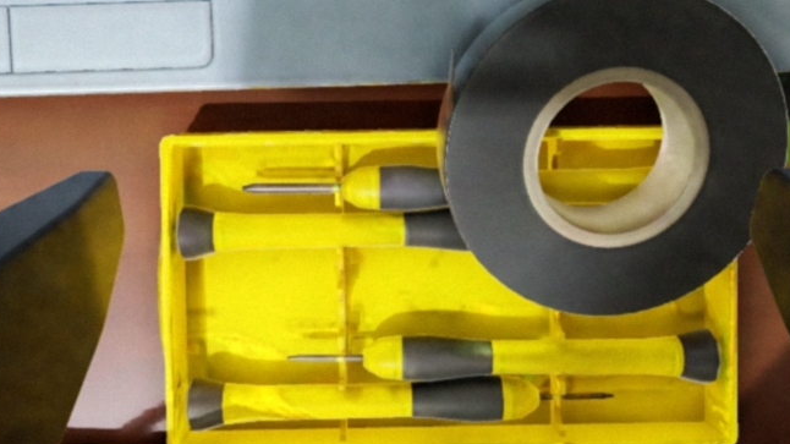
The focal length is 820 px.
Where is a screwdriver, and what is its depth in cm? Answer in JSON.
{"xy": [492, 357], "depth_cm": 19.6}
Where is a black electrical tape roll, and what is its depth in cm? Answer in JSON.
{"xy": [643, 248], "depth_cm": 17.7}
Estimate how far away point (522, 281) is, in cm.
17.9
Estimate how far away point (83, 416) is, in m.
0.211
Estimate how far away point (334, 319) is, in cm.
20.8
